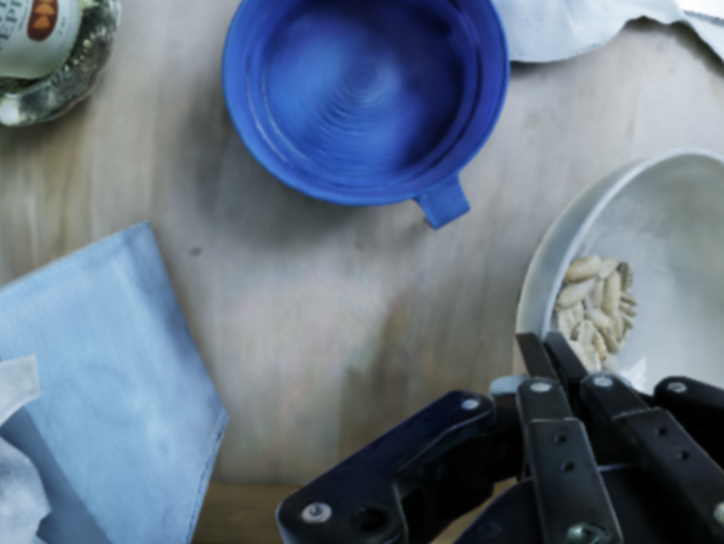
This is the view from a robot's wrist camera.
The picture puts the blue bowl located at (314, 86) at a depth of 22.1 cm.
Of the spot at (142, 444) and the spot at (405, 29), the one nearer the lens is the spot at (142, 444).
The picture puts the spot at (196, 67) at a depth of 22.1 cm.
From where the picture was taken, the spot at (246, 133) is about 18.6 cm away.
